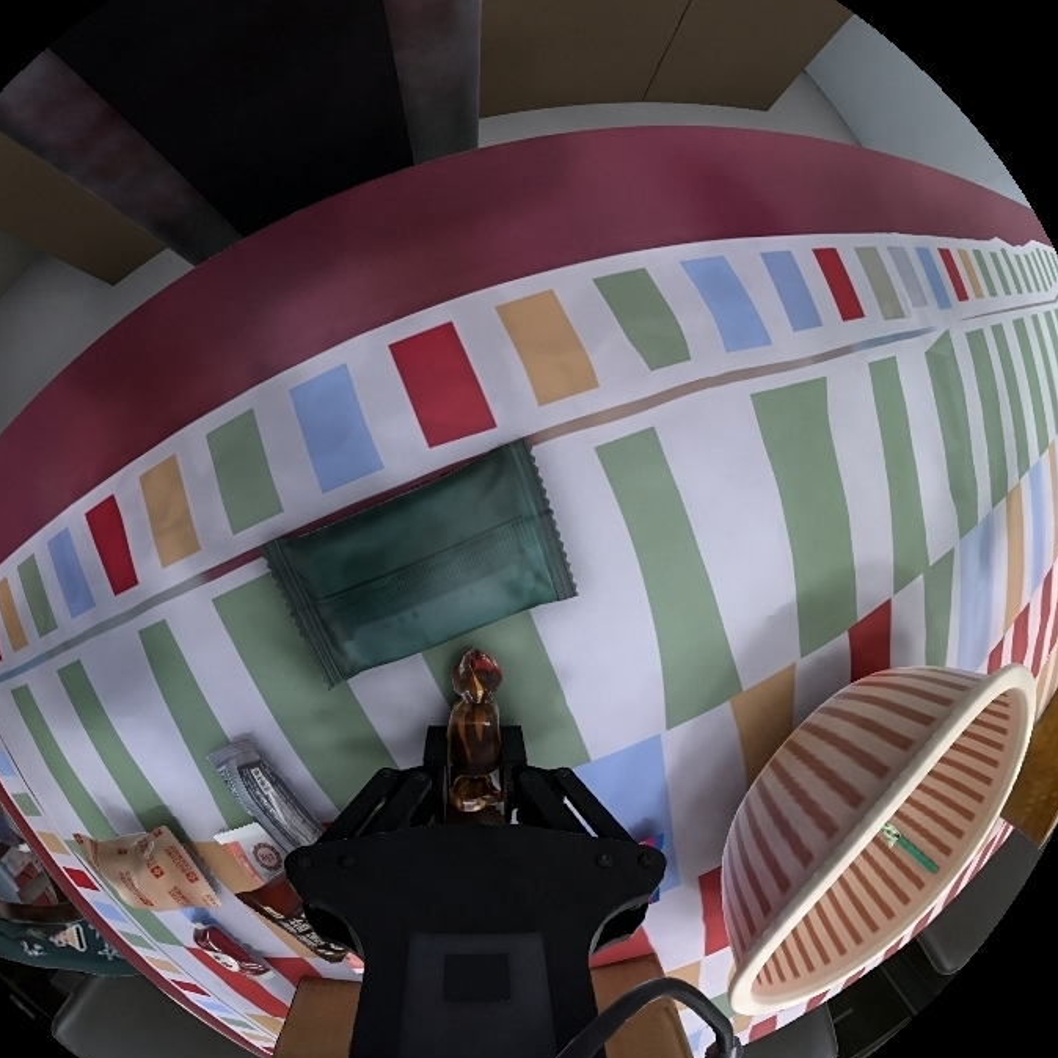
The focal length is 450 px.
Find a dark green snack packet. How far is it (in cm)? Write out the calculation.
Position in the image: (423, 558)
Opposite edges: (290, 615), (552, 516)
Apparent span = sqrt((552 - 290)^2 + (615 - 516)^2) = 280 px
Physical span: about 8.9 cm
Distance = focal length * physical span / apparent span = 450 * 8.9 / 280 = 14.3 cm
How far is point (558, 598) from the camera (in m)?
0.140
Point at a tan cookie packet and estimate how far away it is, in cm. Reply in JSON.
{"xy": [154, 884], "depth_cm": 13.8}
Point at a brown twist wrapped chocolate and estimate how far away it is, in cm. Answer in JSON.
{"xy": [477, 752], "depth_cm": 13.7}
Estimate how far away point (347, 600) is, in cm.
13.7
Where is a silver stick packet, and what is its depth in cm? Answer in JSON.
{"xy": [286, 824], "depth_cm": 14.5}
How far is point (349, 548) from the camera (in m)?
0.136
